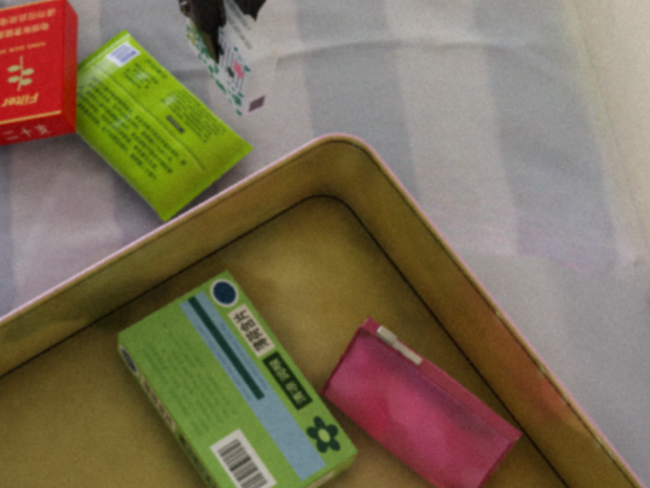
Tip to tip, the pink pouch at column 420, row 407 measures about 95 mm.
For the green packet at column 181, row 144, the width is 63 mm.
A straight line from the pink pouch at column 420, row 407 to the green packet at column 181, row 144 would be 201 mm long.
